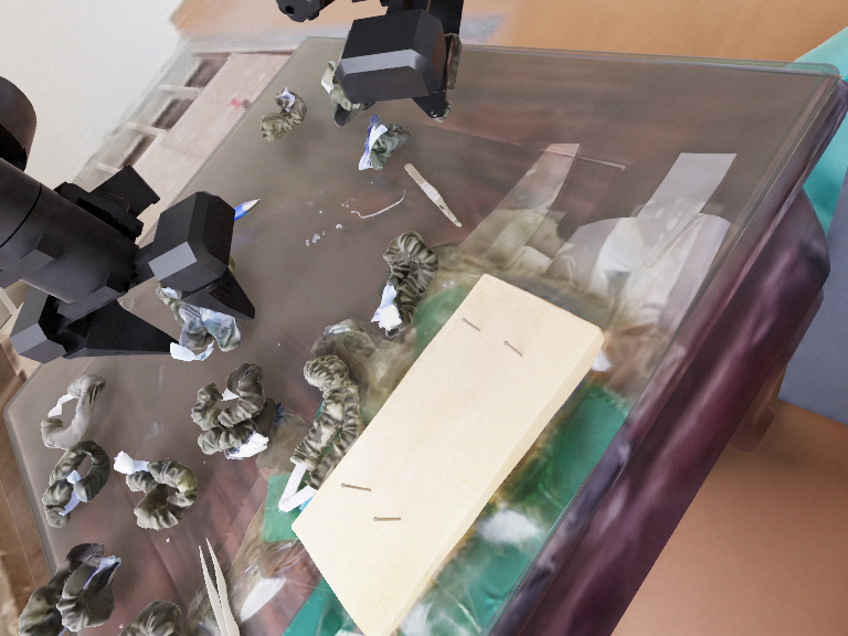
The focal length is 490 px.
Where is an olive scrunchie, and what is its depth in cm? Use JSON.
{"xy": [407, 248], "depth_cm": 32.9}
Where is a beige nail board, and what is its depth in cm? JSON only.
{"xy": [410, 526], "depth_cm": 24.7}
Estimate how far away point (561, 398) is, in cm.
25.2
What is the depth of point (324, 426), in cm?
30.7
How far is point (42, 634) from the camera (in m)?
0.31
